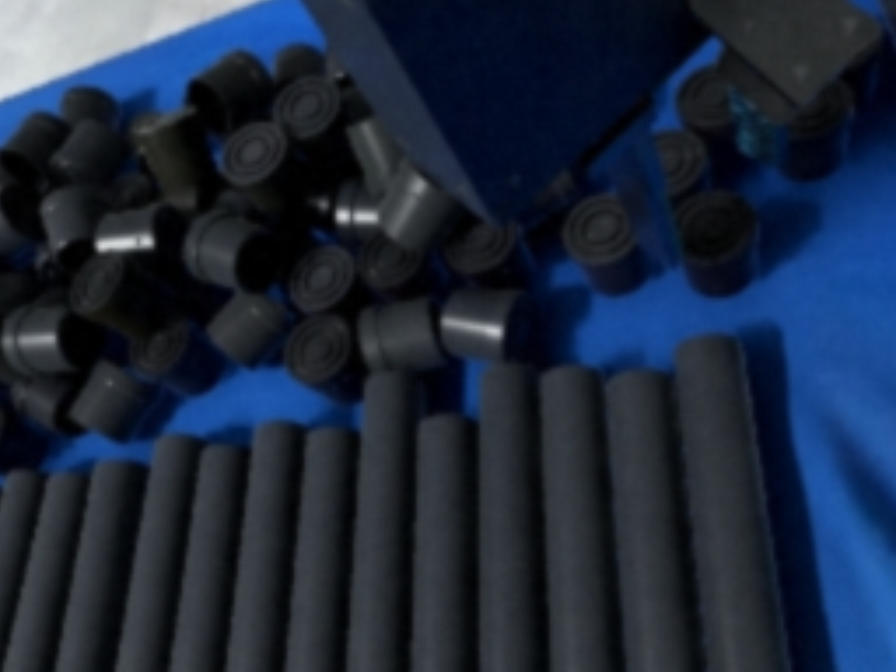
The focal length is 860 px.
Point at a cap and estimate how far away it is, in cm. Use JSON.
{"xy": [708, 243], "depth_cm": 32.0}
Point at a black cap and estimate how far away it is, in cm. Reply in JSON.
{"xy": [33, 134], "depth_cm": 44.8}
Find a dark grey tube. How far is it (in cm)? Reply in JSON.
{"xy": [642, 435], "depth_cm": 30.0}
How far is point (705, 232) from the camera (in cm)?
32.0
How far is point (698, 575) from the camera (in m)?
0.28
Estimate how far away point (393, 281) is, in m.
0.36
